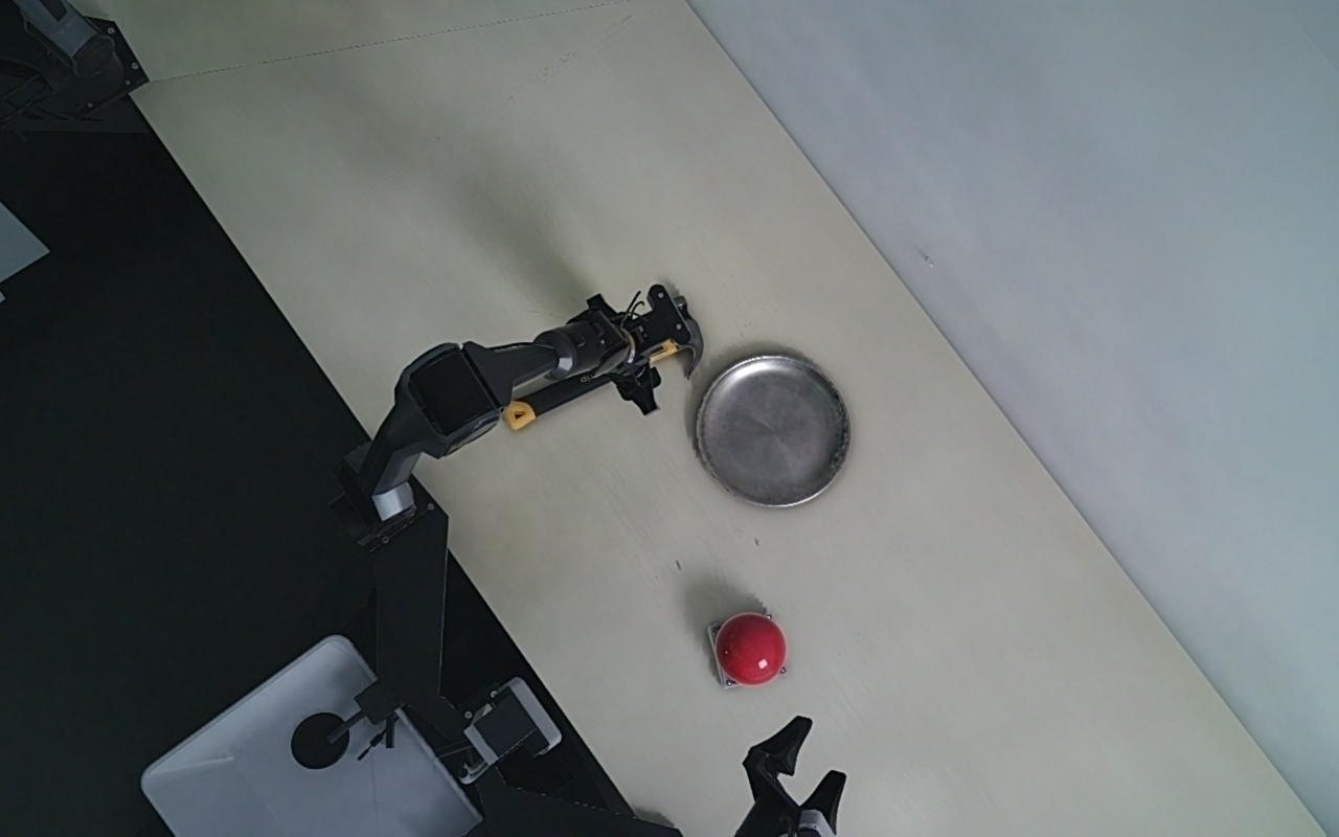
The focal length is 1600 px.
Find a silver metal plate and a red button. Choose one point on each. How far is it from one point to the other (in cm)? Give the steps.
Silver metal plate: pixel (749, 411), depth ≈ 210.3 cm
Red button: pixel (759, 643), depth ≈ 196.9 cm
Difference across the image ≈ 28.7 cm
Depth difference = 210.3 - 196.9 = 13.4 cm
Distance = sqrt(difference across the image^2 + depth difference^2) = sqrt(28.7^2 + 13.4^2) = 31.7 cm
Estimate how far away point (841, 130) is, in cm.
201.7
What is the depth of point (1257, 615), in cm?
183.7
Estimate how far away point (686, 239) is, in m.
2.142
